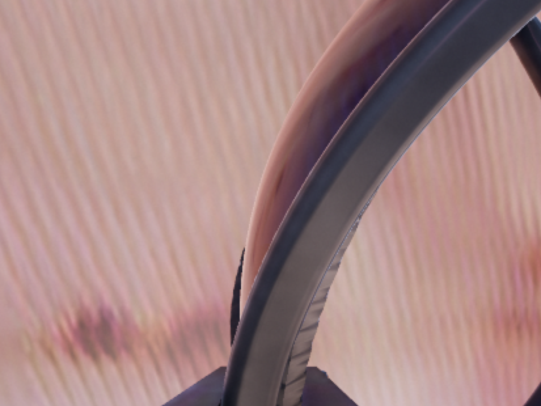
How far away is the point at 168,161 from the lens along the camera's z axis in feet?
0.674

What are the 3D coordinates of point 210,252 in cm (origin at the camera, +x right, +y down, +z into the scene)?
(-1.3, 1.1, 21.5)

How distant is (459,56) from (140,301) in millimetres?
146

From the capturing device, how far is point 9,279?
215mm

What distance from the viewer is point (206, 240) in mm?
214

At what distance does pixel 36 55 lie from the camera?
0.636ft

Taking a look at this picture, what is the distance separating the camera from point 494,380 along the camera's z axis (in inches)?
9.28

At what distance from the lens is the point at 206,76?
0.198m

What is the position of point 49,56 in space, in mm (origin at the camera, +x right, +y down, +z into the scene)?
(-44, -29, 194)

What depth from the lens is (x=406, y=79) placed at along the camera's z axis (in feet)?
0.284

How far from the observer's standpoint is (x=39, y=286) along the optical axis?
216mm

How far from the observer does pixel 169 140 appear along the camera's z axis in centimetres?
20.3

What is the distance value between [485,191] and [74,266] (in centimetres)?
9.3

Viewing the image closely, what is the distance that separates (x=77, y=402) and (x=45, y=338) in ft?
0.063

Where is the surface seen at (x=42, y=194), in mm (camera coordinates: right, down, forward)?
(-48, -2, 207)

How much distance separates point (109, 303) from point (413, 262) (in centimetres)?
7.0

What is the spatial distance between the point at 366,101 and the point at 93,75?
11.8cm
